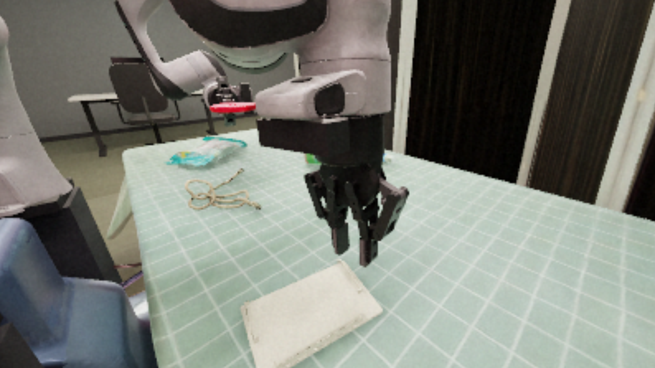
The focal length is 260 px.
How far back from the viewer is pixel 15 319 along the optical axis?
0.450 m

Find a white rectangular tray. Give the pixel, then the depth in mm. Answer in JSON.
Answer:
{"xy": [320, 311], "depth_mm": 315}

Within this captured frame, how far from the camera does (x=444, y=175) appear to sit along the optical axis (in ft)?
2.157

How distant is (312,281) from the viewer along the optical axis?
35.9 centimetres

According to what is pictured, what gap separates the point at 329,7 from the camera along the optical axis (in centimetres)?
19.4

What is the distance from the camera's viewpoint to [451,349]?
259mm

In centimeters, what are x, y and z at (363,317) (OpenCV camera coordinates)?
(4.5, 15.2, 30.0)

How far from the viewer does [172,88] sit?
77.0 cm

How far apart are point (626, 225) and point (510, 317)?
36.1cm

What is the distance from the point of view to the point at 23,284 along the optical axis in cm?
46.5

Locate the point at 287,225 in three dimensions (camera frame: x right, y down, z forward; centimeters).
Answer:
(-6.8, 7.4, 49.9)

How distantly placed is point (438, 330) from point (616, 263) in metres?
0.307

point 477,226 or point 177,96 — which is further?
point 177,96

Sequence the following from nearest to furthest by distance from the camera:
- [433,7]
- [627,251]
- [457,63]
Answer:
[627,251] → [433,7] → [457,63]

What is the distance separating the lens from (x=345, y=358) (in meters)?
0.266

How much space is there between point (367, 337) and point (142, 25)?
2.906ft

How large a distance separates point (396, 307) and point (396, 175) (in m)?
0.423

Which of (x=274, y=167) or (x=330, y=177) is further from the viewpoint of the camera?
(x=274, y=167)
